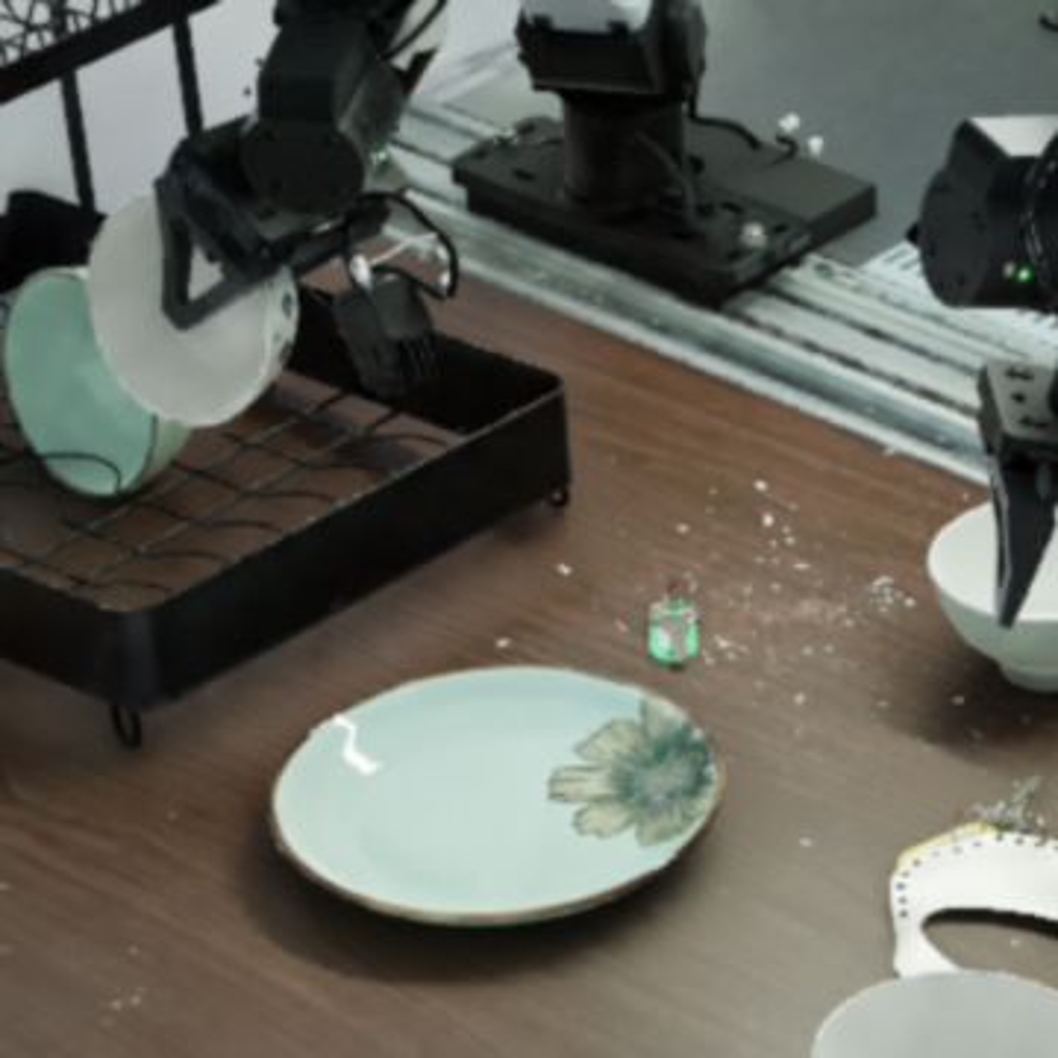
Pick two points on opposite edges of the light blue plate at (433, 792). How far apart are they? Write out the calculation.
Physical size ≈ 20.0 cm
Edge pixels: (268, 794), (722, 794)
Size in the image = 722 − 268 = 454 px
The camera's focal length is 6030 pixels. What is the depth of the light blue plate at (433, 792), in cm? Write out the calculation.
Depth = focal length × physical size ÷ size in the image = 6030 × 20.0 ÷ 454 = 265.6 cm
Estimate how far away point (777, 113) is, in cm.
324.7
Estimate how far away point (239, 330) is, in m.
2.778
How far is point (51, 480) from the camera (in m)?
2.935
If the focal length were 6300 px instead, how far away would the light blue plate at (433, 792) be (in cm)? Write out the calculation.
Depth = focal length × physical size ÷ size in the image = 6300 × 20.0 ÷ 454 = 277.5 cm
